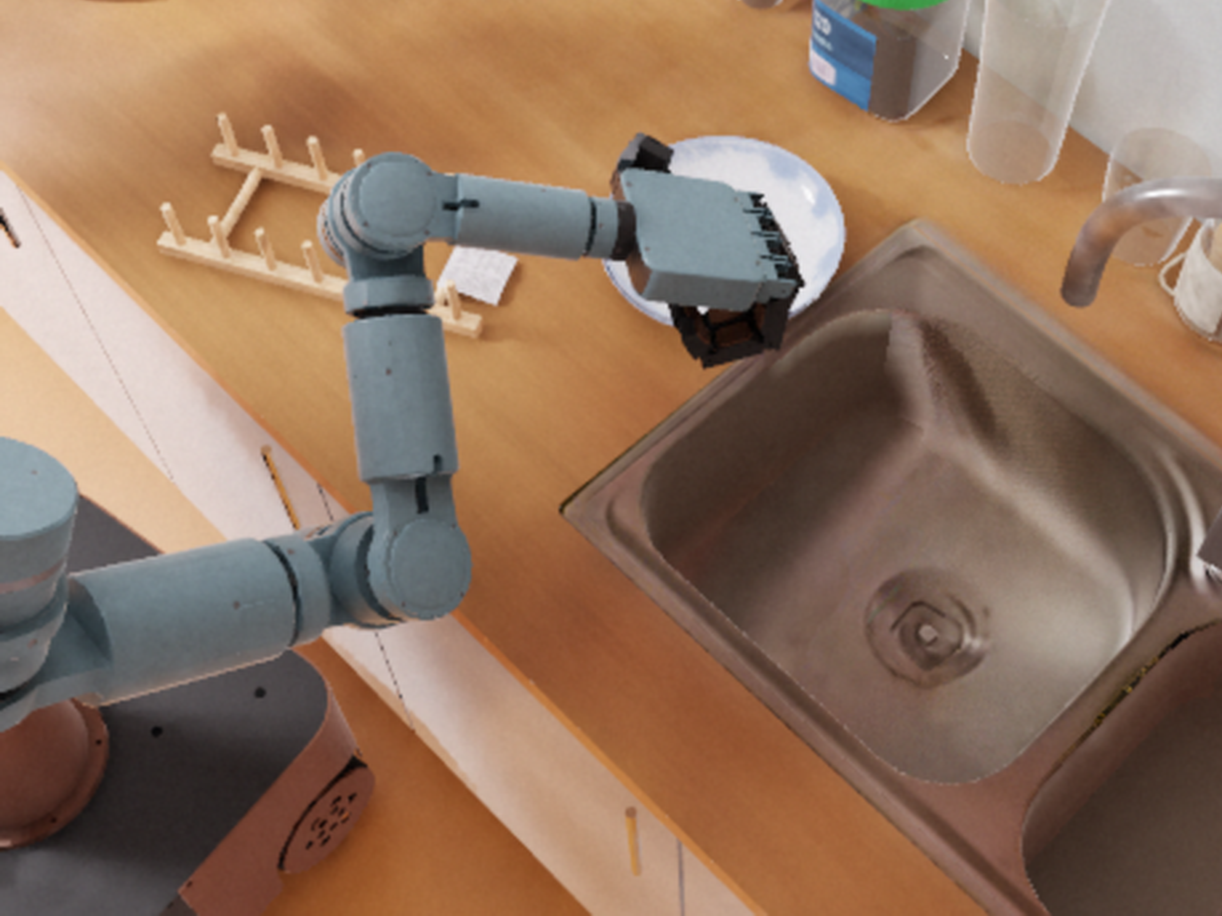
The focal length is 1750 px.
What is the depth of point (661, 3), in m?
1.67
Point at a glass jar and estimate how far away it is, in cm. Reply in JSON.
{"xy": [1218, 280], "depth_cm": 144.5}
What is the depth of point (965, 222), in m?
1.56
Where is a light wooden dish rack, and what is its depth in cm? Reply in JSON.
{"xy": [222, 155], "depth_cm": 152.1}
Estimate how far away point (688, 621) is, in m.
1.34
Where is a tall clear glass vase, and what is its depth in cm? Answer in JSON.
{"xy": [1028, 51], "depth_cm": 142.7}
